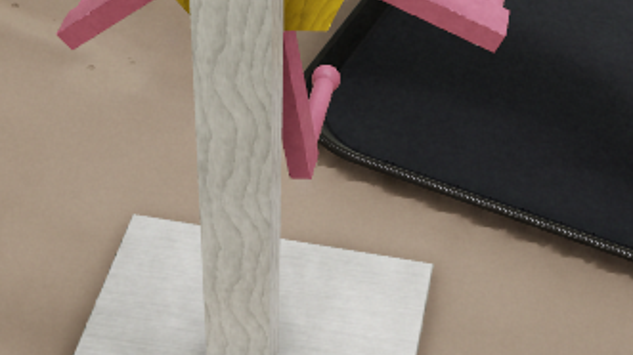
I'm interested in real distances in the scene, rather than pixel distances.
Query: Straight-line distance, the spot at pixel <316, 352> to the spot at pixel <574, 123>?
Result: approximately 23.1 cm
Query: Estimate depth: the spot at pixel <425, 331>.
Result: approximately 65.2 cm
Query: Straight-line distance, the spot at pixel <425, 331> to the spot at pixel <111, 344>?
Result: approximately 15.3 cm
Query: Estimate the true distance between the spot at pixel <557, 182> and the spot at pixel <354, 252>.
Result: approximately 12.9 cm
Query: Distance of the spot at pixel <354, 252> from camera < 30 cm? True or false?
Result: false
Query: Range to the spot at pixel <557, 182>?
Result: approximately 72.6 cm
Query: Is the separation between the spot at pixel <111, 344> and the camera under 44 cm? True or false?
Result: false
Query: I want to know how far the spot at pixel <316, 352> is from the camera.
Result: approximately 63.0 cm
